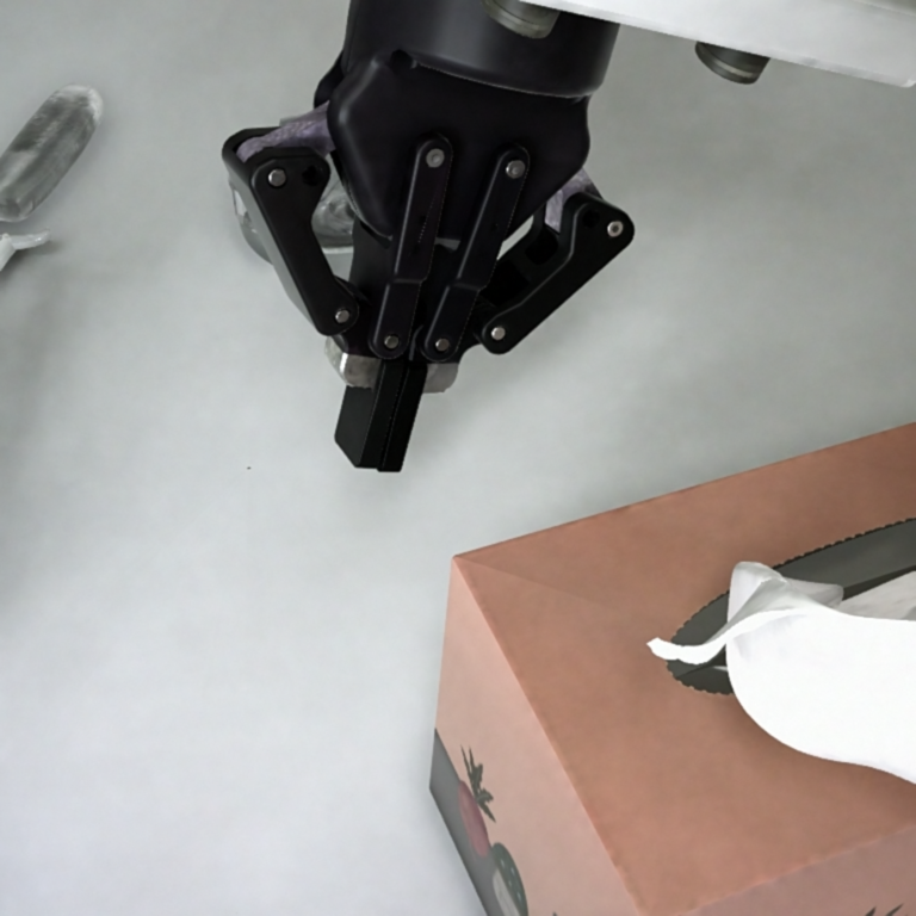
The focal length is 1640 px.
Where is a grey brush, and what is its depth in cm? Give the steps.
Location: (41, 137)
Endpoints: (19, 132), (68, 170)
Size in the image = sqrt((68 - 19)^2 + (170 - 132)^2) = 62 px
Real size ≈ 2.8 cm
Depth = focal length * real size / size in the image = 1640 * 2.8 / 62 = 74.1 cm
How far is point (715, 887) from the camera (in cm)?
37.8
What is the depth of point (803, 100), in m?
0.80
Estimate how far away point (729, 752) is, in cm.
40.1
